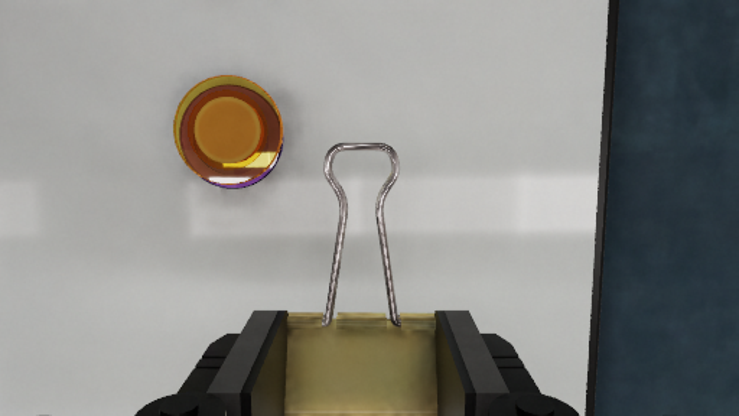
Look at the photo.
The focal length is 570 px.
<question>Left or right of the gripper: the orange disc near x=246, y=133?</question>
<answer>Left.</answer>
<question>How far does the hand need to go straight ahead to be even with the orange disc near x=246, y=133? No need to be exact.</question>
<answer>About 5 centimetres.</answer>
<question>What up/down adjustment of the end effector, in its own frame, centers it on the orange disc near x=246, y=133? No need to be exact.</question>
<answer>4 centimetres up.</answer>
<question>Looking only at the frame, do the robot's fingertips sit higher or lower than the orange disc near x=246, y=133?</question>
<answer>Lower.</answer>
